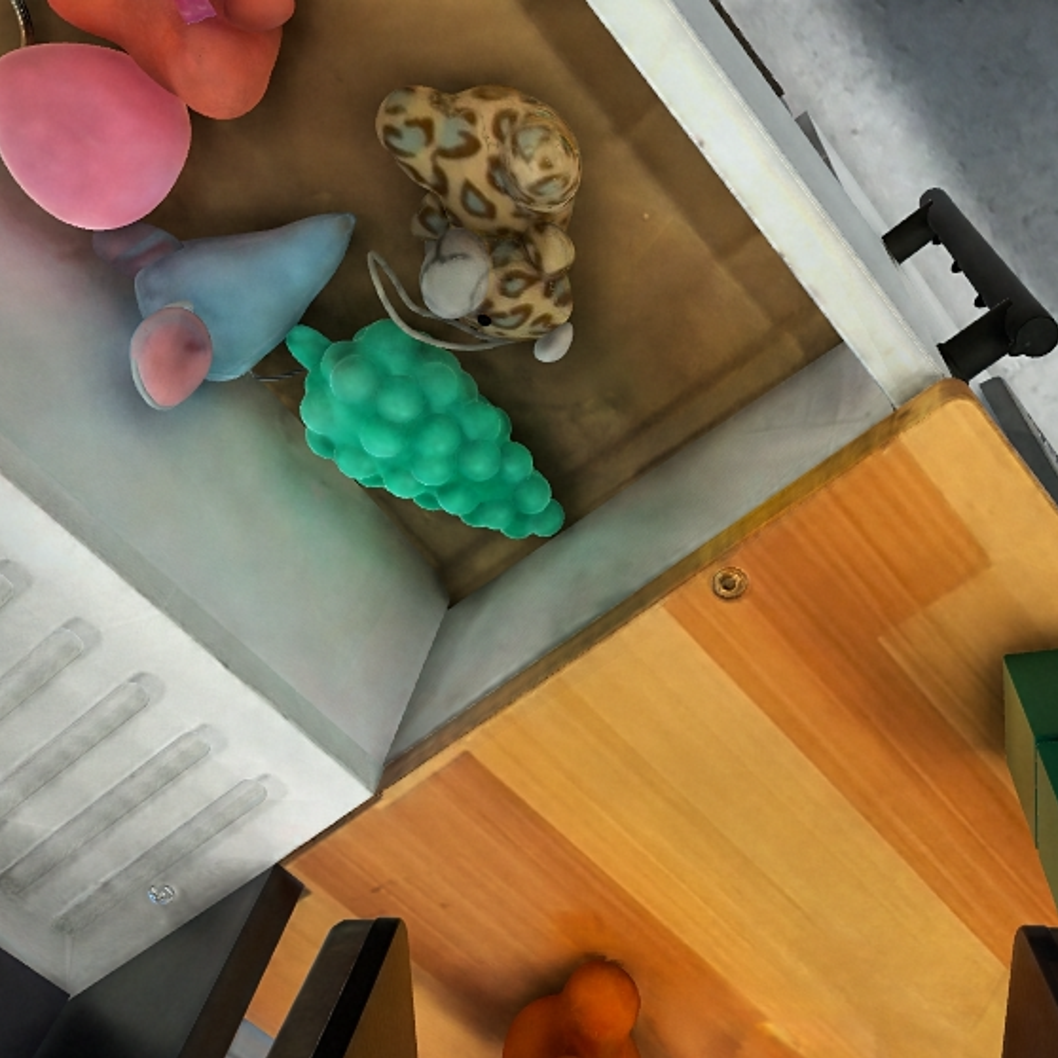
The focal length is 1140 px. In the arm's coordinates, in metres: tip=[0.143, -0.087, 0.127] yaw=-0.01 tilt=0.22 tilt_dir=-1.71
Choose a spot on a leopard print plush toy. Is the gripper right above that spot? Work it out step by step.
Leopard print plush toy: pixel (522, 179)
Where the gripper would land: (715, 347)
Offset right in the image ~ -0.042 m
Offset up in the image ~ 0.049 m
Image right, in the arm's axes = (cos(yaw), sin(yaw)) = (cos(-0.01), sin(-0.01)) = (1.000, -0.010)
Image up, in the arm's axes = (-sin(yaw), cos(yaw)) = (0.010, 1.000)
Move = offset right * image right + offset up * image up = -0.042 * (1.000, -0.010) + 0.049 * (0.010, 1.000) = (-0.042, 0.049) m
New position = tip + move = (0.143, -0.087) + (-0.042, 0.049) = (0.101, -0.038) m
Length of the move = sqrt((-0.042)**2 + 0.049**2) = 0.065 m
Lined up (within 0.02 m)? 0.065 >= 0.02, so no
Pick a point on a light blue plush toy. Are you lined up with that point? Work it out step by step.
Light blue plush toy: pixel (241, 310)
Where the gripper would land: (715, 347)
Offset right in the image ~ -0.121 m
Offset up in the image ~ 0.011 m
Image right, in the arm's axes = (cos(yaw), sin(yaw)) = (cos(-0.01), sin(-0.01)) = (1.000, -0.010)
Image up, in the arm's axes = (-sin(yaw), cos(yaw)) = (0.010, 1.000)
Move = offset right * image right + offset up * image up = -0.121 * (1.000, -0.010) + 0.011 * (0.010, 1.000) = (-0.121, 0.012) m
New position = tip + move = (0.143, -0.087) + (-0.121, 0.012) = (0.022, -0.075) m
Length of the move = sqrt((-0.121)**2 + 0.012**2) = 0.122 m
Lined up (within 0.02 m)? 0.122 >= 0.02, so no
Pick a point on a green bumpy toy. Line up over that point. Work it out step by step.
Green bumpy toy: pixel (431, 435)
Where the gripper would land: (715, 347)
Offset right in the image ~ -0.073 m
Offset up in the image ~ -0.019 m
Image right, in the arm's axes = (cos(yaw), sin(yaw)) = (cos(-0.01), sin(-0.01)) = (1.000, -0.010)
Image up, in the arm's axes = (-sin(yaw), cos(yaw)) = (0.010, 1.000)
Move = offset right * image right + offset up * image up = -0.073 * (1.000, -0.010) + (-0.019) * (0.010, 1.000) = (-0.073, -0.018) m
New position = tip + move = (0.143, -0.087) + (-0.073, -0.018) = (0.070, -0.105) m
Length of the move = sqrt((-0.073)**2 + (-0.018)**2) = 0.075 m
Lined up to begin with (within 0.02 m)? 0.075 >= 0.02, so no
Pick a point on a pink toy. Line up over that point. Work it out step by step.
Pink toy: pixel (135, 143)
Where the gripper would land: (715, 347)
Offset right in the image ~ -0.132 m
Offset up in the image ~ 0.054 m
Image right, in the arm's axes = (cos(yaw), sin(yaw)) = (cos(-0.01), sin(-0.01)) = (1.000, -0.010)
Image up, in the arm's axes = (-sin(yaw), cos(yaw)) = (0.010, 1.000)
Move = offset right * image right + offset up * image up = -0.132 * (1.000, -0.010) + 0.054 * (0.010, 1.000) = (-0.131, 0.055) m
New position = tip + move = (0.143, -0.087) + (-0.131, 0.055) = (0.012, -0.032) m
Length of the move = sqrt((-0.131)**2 + 0.055**2) = 0.142 m
Lined up to begin with (within 0.02 m)? 0.142 >= 0.02, so no
